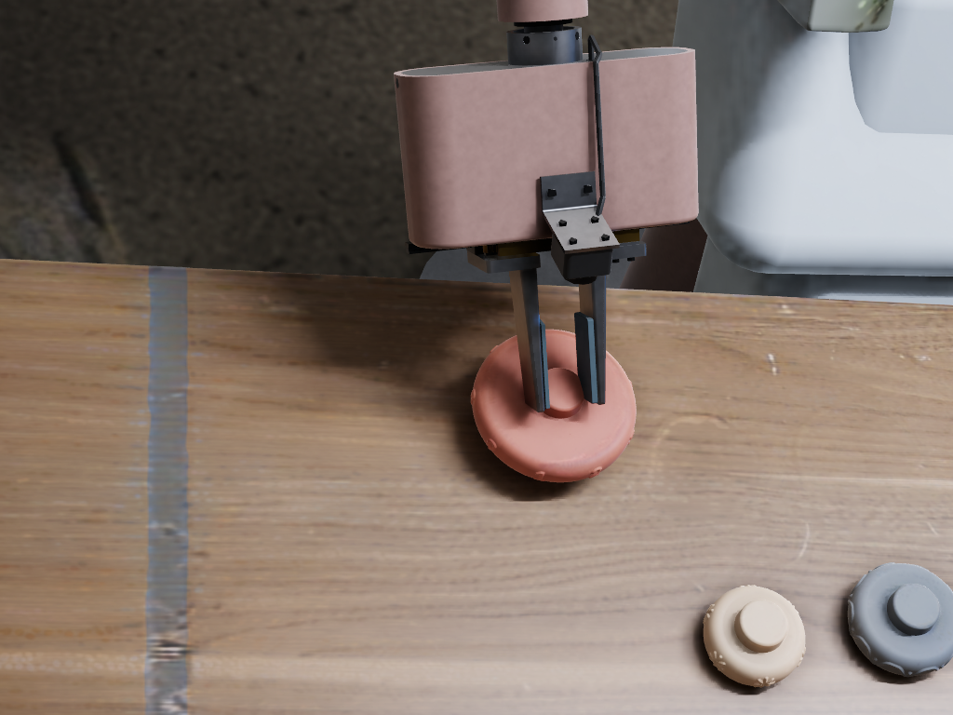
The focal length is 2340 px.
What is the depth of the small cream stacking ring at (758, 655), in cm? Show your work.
True size: about 5.0 cm
Edge pixels: (734, 589), (774, 683)
Size in pixels = sqrt((774 - 734)^2 + (683 - 589)^2) = 102 px
Distance = focal length * true size / size in pixels = 2340 * 5.0 / 102 = 114.7 cm
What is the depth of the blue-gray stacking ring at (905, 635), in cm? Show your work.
True size: about 5.7 cm
Edge pixels: (900, 563), (900, 674)
Size in pixels = 674 - 563 = 111 px
Distance = focal length * true size / size in pixels = 2340 * 5.7 / 111 = 120.2 cm
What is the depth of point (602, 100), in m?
1.115
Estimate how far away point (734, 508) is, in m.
1.196
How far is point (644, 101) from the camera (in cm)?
112.1
